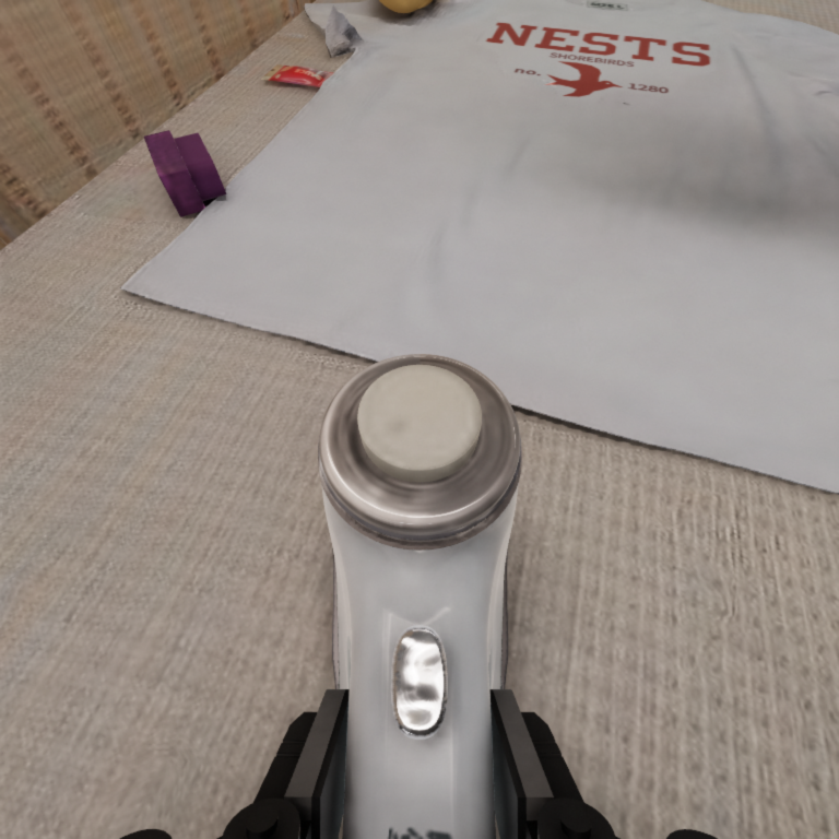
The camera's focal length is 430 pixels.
Judging from the image, the purple toy block is about 6.5 centimetres long.
To grasp the purple toy block, the gripper must open about 4.1 centimetres.
Looking at the purple toy block and the red packet, what sits nearer the lens is the purple toy block.
